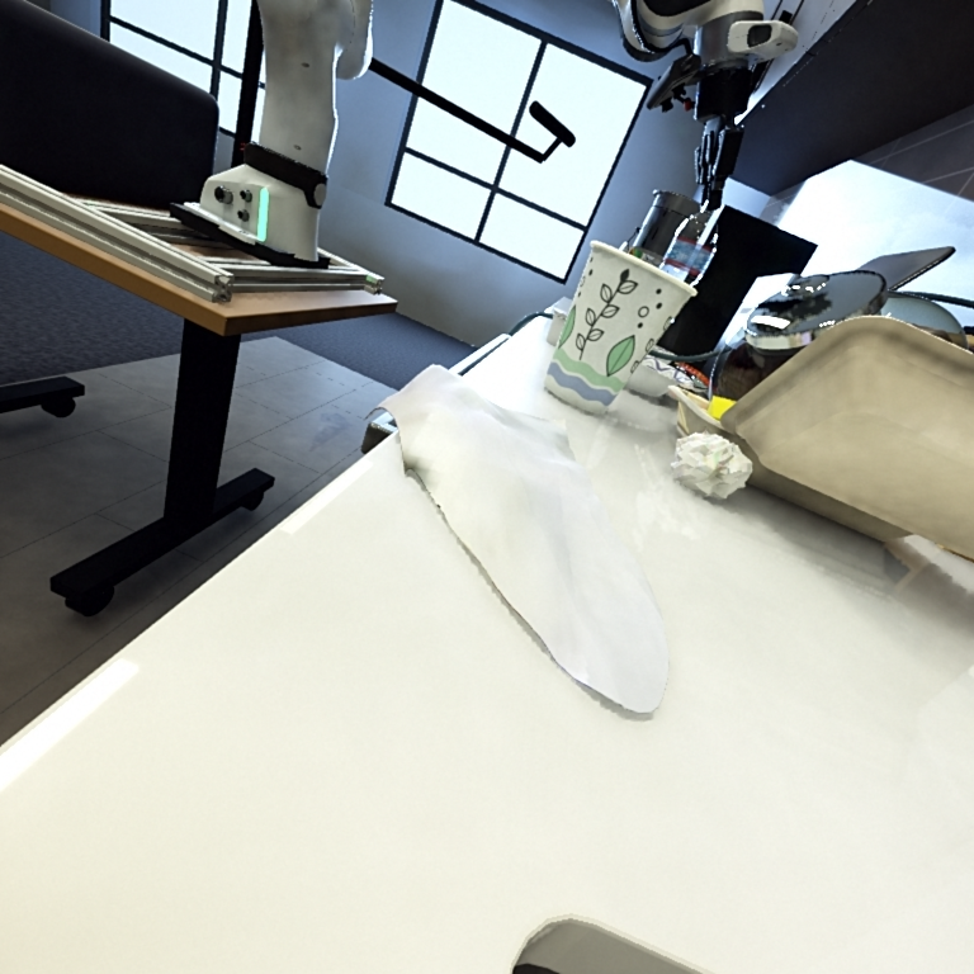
0.8 inches wide hole, the crumpled paper at 717,472 pass or not
Answer yes or no. Answer: No.
Of the clear plastic water bottle at 704,227 and the white patterned paper cup at 595,331, which has the smaller depth? Use a full sentence. Answer: Looking at the clear plastic water bottle at 704,227 and the white patterned paper cup at 595,331, what sits nearer the lens is the white patterned paper cup.
Does the crumpled paper at 717,472 or the white napkin at 530,496 sit farther from the camera? Use a full sentence. Answer: For the crumpled paper at 717,472 versus the white napkin at 530,496, the deeper object is the crumpled paper.
